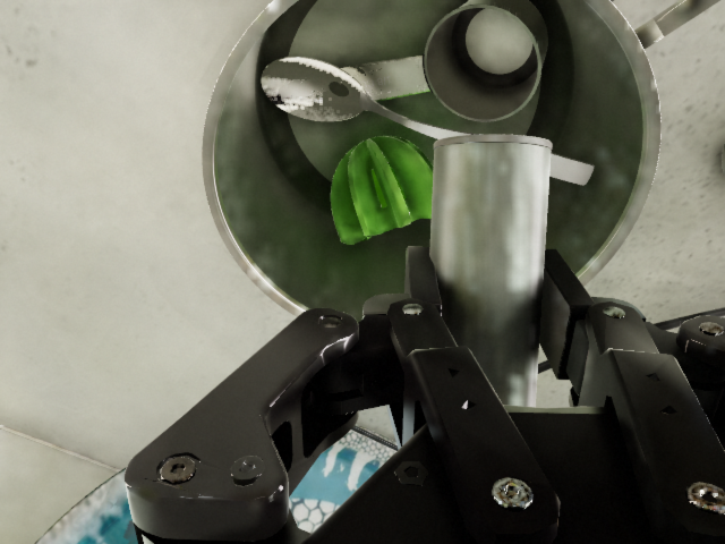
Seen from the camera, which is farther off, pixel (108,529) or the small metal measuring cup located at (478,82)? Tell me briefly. Farther: pixel (108,529)
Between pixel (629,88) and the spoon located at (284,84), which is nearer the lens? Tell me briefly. Pixel (629,88), it seems.
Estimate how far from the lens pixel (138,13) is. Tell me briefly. It's 27.6cm away.
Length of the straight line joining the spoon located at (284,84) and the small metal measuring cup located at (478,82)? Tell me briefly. About 9.7cm apart.
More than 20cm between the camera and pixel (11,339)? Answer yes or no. Yes
